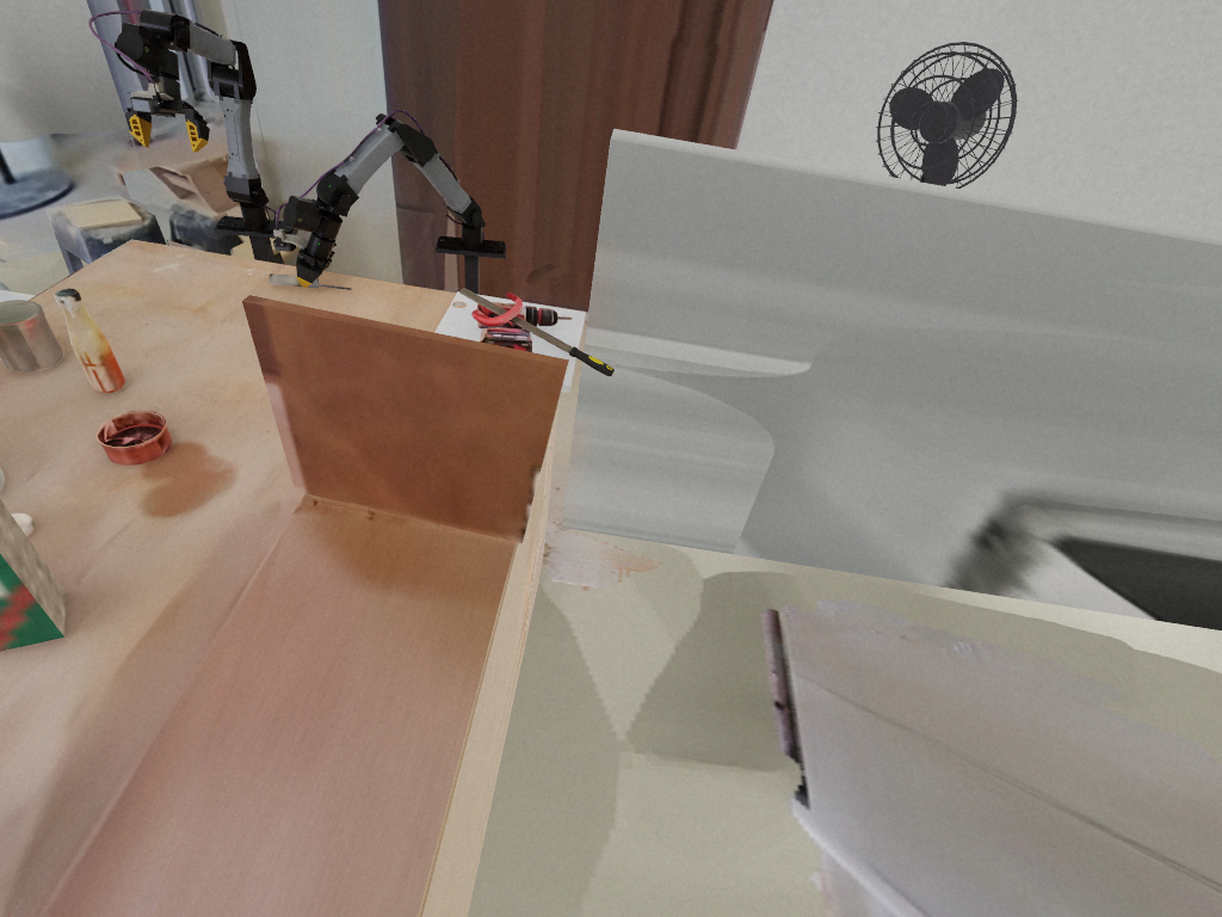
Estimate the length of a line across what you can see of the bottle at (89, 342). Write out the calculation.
True span ≈ 17.0 cm
Opposite edges: (73, 310), (113, 391)
Apparent span = √((113 − 73)² + (391 − 310)²) = 90 px
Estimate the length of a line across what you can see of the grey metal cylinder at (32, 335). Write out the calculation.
True span ≈ 14.1 cm
Opposite edges: (32, 301), (32, 372)
Apparent span = 372 − 301 = 71 px
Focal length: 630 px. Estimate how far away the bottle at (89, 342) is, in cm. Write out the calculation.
Distance from the camera = focal length × true span / apparent span = 630 × 17.0 / 90 = 119.0 cm
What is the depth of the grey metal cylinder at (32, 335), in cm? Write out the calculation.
Distance from the camera = focal length × true span / apparent span = 630 × 14.1 / 71 = 125.1 cm
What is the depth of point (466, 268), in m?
1.992
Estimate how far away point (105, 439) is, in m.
1.142
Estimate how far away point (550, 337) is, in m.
1.549
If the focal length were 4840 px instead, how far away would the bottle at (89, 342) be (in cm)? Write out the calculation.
Distance from the camera = focal length × true span / apparent span = 4840 × 17.0 / 90 = 914.2 cm
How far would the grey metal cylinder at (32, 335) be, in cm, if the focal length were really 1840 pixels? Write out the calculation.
Distance from the camera = focal length × true span / apparent span = 1840 × 14.1 / 71 = 365.4 cm
